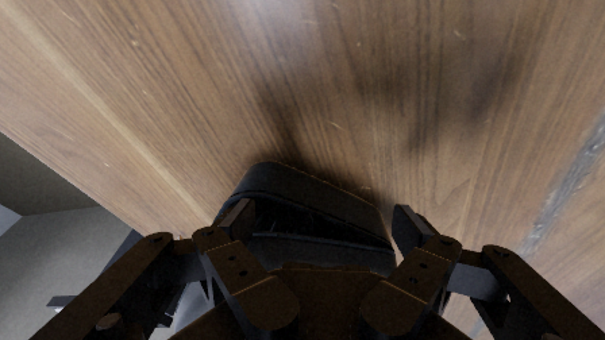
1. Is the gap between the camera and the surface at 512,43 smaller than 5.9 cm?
No.
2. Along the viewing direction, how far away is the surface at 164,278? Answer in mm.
96 mm.
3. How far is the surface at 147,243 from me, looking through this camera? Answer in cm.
9.4 cm.
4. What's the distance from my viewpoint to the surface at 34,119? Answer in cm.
20.5 cm.
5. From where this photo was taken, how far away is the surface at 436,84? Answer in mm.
147 mm.
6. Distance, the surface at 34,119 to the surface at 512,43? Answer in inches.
13.6 in.
